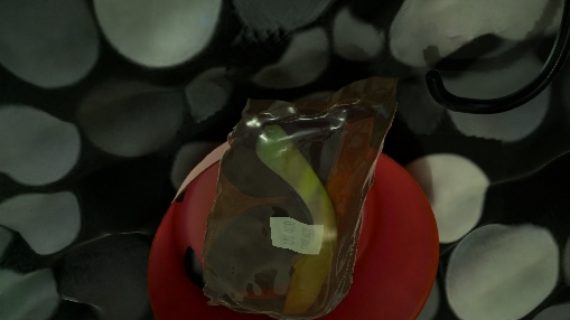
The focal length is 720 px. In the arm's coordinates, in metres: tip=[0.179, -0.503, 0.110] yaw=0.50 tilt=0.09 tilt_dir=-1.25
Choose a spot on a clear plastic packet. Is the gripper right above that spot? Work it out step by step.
Clear plastic packet: at (301, 191)
Where the gripper would land: (253, 50)
Error right in the image ~ 0.017 m
Error up in the image ~ -0.039 m
Image right, in the arm's axes = (cos(yaw), sin(yaw)) = (cos(0.50), sin(0.50)) = (0.878, 0.479)
Image up, in the arm's axes = (-sin(yaw), cos(yaw)) = (-0.479, 0.878)
Move = error right * image right + error up * image up = 0.017 * (0.878, 0.479) + (-0.039) * (-0.479, 0.878) = (0.034, -0.026) m
Goal = tip + move = (0.179, -0.503) + (0.034, -0.026) = (0.213, -0.529) m
Length of the move = sqrt(0.034**2 + (-0.026)**2) = 0.043 m
Lined up (within 0.02 m)? 0.043 >= 0.02, so no
